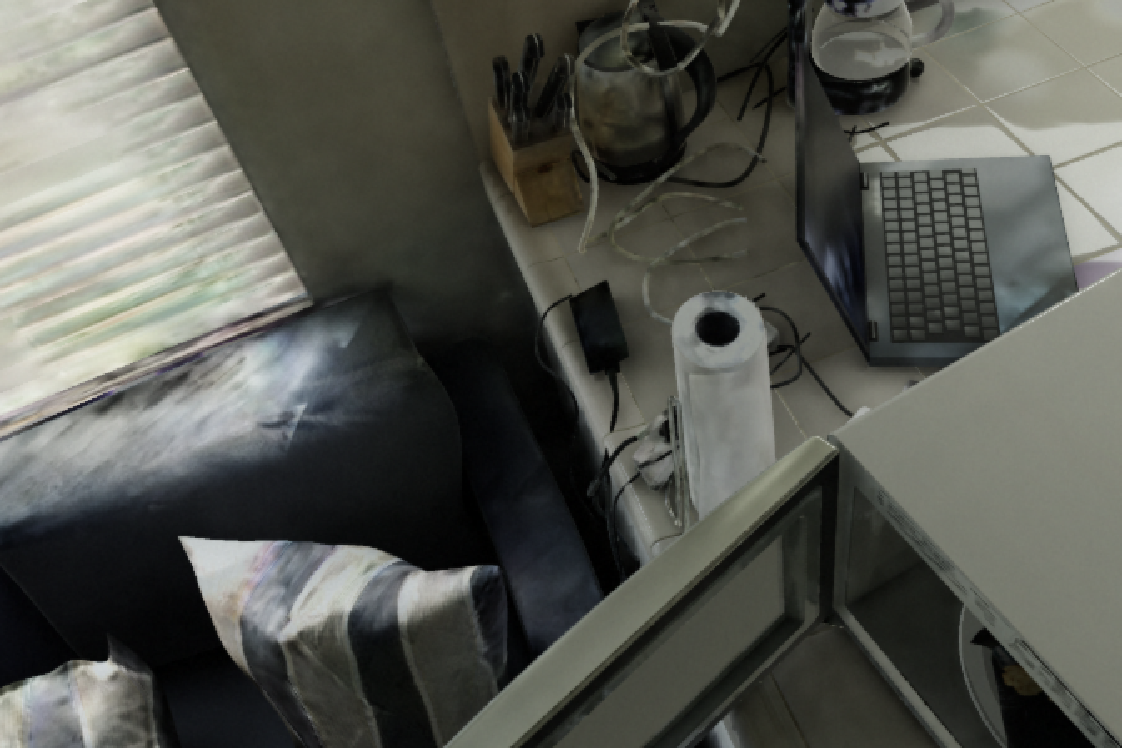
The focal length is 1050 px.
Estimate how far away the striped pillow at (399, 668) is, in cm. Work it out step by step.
Actual span ≈ 36.7 cm
Edges: (235, 662), (508, 673)
Apparent span = sqrt((508 - 235)^2 + (673 - 662)^2) = 273 px
Distance from the camera = focal length * actual span / apparent span = 1050 * 36.7 / 273 = 141.2 cm
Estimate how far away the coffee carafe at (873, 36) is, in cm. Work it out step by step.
Actual span ≈ 19.0 cm
Edges: (810, 50), (953, 20)
Apparent span = sqrt((953 - 810)^2 + (50 - 20)^2) = 146 px
Distance from the camera = focal length * actual span / apparent span = 1050 * 19.0 / 146 = 136.6 cm
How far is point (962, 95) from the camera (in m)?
1.46
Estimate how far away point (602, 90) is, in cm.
138.9
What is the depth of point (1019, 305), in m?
1.20
